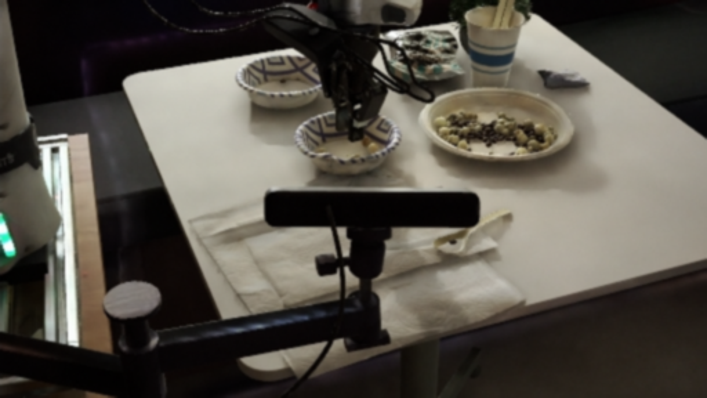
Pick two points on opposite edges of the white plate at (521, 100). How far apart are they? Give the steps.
Physical size ≈ 22.4 cm
Opposite edges: (419, 125), (574, 125)
Apparent size = 574 - 419 = 155 px
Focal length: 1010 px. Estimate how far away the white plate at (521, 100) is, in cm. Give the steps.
Distance from the camera = focal length * physical size / apparent size = 1010 * 22.4 / 155 = 146.0 cm
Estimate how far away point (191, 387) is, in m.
2.10
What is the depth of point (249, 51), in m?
2.21
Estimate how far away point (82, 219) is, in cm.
133.6
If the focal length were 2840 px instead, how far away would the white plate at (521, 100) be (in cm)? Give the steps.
Distance from the camera = focal length * physical size / apparent size = 2840 * 22.4 / 155 = 410.4 cm
